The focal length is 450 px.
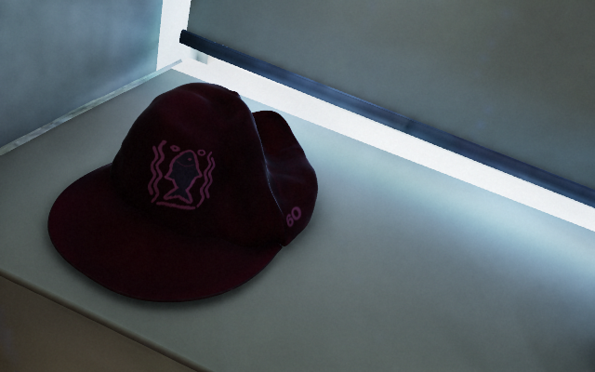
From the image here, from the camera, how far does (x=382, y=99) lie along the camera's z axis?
1.919 ft

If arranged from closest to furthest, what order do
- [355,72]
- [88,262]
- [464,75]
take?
[88,262], [464,75], [355,72]

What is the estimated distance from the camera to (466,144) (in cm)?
57.3

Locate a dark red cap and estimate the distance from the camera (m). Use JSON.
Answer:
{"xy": [189, 189], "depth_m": 0.389}

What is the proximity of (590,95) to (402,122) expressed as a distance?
0.210 meters

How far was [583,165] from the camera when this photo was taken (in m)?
0.545

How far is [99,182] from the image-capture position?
0.413m

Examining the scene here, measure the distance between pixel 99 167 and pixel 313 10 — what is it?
318mm

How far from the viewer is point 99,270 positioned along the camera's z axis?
34.1 centimetres

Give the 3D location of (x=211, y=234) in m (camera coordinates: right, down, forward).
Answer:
(-0.075, 0.043, 0.394)

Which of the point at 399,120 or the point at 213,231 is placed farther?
the point at 399,120

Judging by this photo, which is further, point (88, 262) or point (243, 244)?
point (243, 244)

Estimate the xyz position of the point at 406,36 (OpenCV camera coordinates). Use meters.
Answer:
(0.131, -0.179, 0.543)

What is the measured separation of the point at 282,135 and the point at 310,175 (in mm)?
80

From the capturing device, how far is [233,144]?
1.396ft

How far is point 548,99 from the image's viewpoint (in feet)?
1.721

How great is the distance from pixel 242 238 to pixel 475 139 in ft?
1.113

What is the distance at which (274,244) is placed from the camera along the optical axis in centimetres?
41.9
